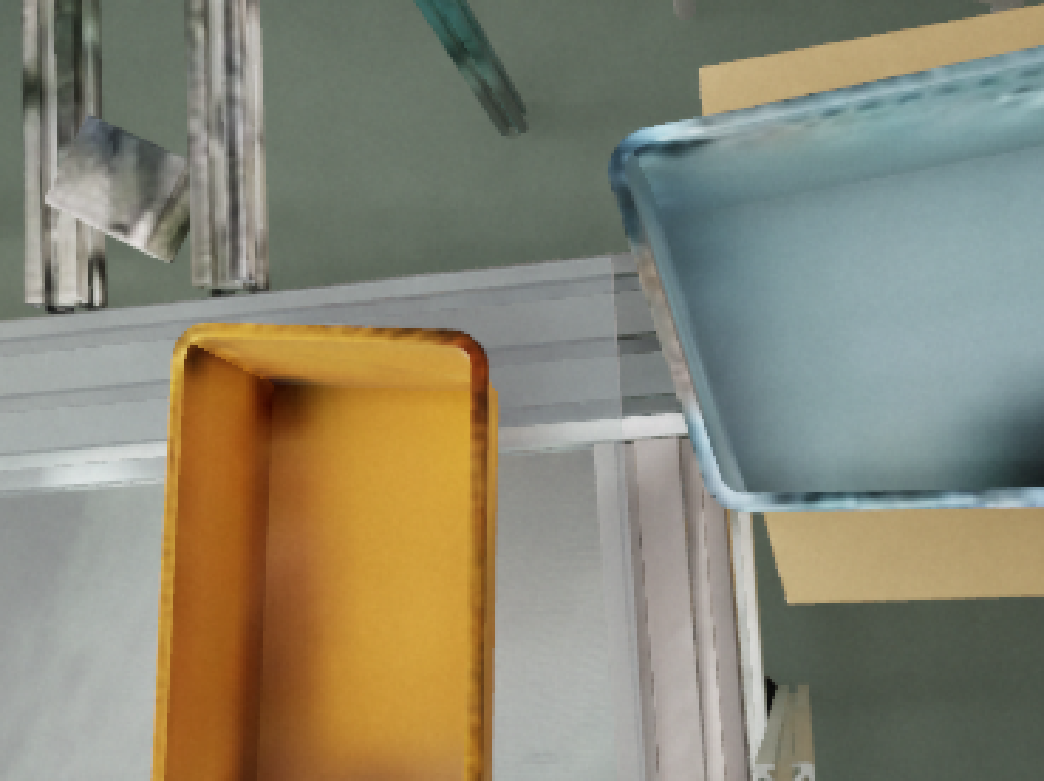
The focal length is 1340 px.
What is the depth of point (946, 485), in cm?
55.8
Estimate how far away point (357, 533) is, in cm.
64.4
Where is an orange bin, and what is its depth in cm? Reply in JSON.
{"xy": [261, 612], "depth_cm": 64.6}
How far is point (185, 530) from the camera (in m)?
0.582
